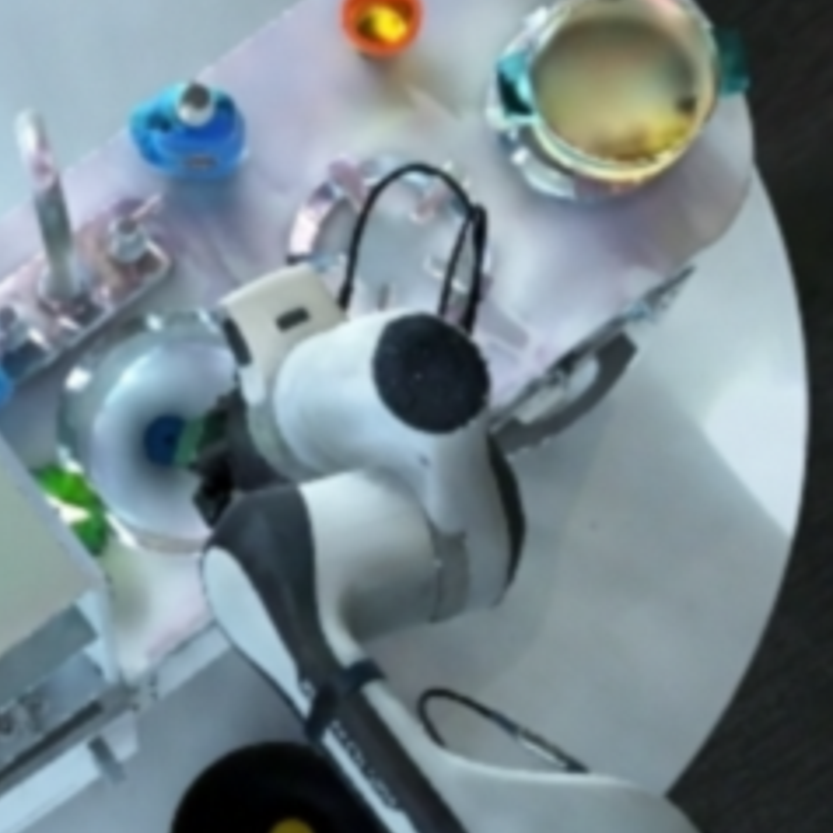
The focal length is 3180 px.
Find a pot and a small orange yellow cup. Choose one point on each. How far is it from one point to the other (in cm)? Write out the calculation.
Pot: pixel (656, 89), depth ≈ 212.8 cm
Small orange yellow cup: pixel (386, 19), depth ≈ 218.0 cm
Offset across the image ≈ 18.1 cm
Depth offset = 218.0 - 212.8 = 5.2 cm
Total distance = √(offset across the image² + depth offset²) = √(18.1² + 5.2²) = 18.8 cm
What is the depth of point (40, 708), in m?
2.156
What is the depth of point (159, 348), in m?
2.159
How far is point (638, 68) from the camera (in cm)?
213.3
